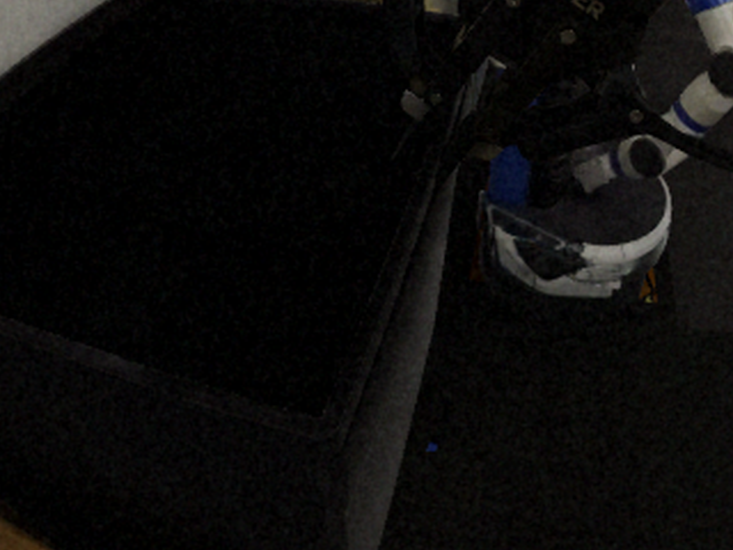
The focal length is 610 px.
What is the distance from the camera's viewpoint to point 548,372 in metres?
1.607

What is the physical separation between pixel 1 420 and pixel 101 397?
0.124m

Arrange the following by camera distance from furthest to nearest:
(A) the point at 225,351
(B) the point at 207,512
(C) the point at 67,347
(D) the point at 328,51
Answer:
(A) the point at 225,351 → (D) the point at 328,51 → (B) the point at 207,512 → (C) the point at 67,347

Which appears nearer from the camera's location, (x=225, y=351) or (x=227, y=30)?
(x=227, y=30)

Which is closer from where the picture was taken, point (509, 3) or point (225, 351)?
point (509, 3)

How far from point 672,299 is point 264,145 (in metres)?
1.631

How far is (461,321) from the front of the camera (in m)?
1.766

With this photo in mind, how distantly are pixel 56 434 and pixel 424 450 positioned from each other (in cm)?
130.9

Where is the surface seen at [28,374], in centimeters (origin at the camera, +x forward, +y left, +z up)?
(21.3, 13.4, -4.0)

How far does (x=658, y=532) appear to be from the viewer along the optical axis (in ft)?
4.047

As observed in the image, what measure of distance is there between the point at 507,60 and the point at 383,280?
102 mm

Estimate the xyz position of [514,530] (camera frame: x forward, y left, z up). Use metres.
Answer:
(1.297, -0.330, -0.597)

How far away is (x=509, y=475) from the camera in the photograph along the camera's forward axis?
1.401 metres

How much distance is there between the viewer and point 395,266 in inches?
8.44

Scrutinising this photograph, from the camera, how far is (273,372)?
56.0cm

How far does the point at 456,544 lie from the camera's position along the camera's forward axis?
1.290m

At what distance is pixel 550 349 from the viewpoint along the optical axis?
5.453ft

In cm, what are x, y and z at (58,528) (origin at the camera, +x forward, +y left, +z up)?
(34.9, 20.9, -16.9)

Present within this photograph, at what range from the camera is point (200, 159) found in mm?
544

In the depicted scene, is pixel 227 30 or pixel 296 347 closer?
pixel 227 30

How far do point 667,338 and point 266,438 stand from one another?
173.1cm

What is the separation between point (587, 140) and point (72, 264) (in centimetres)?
52.9

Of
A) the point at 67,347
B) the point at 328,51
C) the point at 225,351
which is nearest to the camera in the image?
the point at 67,347
